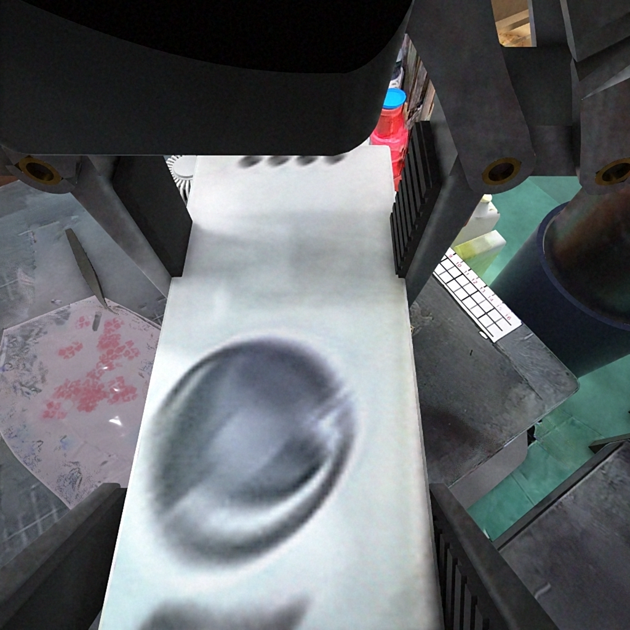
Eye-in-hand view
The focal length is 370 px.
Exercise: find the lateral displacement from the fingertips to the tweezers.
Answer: About 0.184 metres to the left.
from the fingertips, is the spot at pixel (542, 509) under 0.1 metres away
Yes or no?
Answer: no
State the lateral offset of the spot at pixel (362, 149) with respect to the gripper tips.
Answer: Should be 0.027 metres to the right.
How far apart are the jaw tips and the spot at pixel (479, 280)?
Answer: Around 0.281 metres to the spot at pixel (479, 280).
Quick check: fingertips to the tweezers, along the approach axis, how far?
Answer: Approx. 0.218 metres.
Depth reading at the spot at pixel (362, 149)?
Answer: 0.126 metres, roughly.
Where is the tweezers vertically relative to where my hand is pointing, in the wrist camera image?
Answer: Go 0.068 metres up.
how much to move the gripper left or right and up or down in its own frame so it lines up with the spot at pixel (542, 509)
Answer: It's 0.162 metres to the right and 0.089 metres down in the gripper's frame.
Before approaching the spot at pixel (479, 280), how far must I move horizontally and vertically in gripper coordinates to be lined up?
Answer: Aligning the claw with the spot at pixel (479, 280) in the gripper's own frame takes 0.154 metres to the right and 0.064 metres up.
